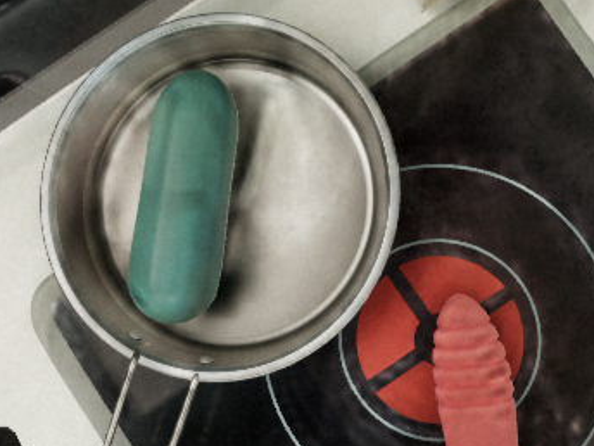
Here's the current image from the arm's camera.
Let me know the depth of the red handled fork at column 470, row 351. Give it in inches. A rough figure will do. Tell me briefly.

Roughly 7 inches from the viewpoint.

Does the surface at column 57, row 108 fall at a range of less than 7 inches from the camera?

no

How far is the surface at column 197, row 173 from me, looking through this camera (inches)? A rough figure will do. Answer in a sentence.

It's 7 inches away.

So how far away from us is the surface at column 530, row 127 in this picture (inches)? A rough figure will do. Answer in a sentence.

That's 8 inches.

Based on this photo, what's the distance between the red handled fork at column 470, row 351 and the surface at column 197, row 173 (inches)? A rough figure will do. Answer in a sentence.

The distance is about 4 inches.

